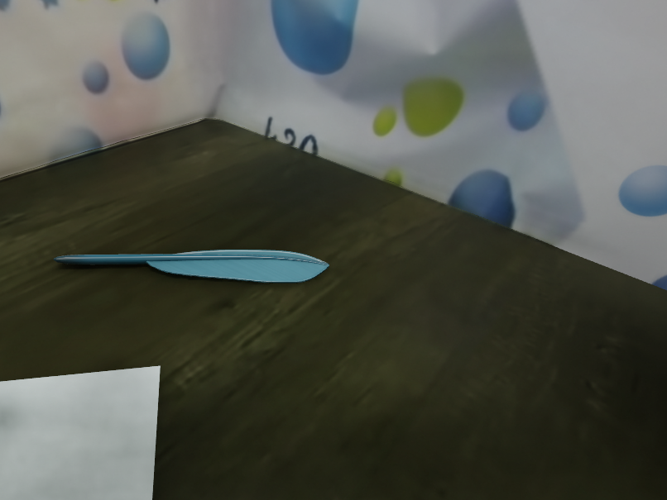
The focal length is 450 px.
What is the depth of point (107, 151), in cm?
48.1
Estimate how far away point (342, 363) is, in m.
0.263
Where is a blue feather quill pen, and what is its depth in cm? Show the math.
Location: (249, 259)
Endpoints: (61, 256), (325, 269)
Size in the image = √((325 − 61)² + (269 − 256)²) = 264 px
Actual size ≈ 18.9 cm
Distance = focal length × actual size ÷ size in the image = 450 × 18.9 ÷ 264 = 32.2 cm
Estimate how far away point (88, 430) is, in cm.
22.0
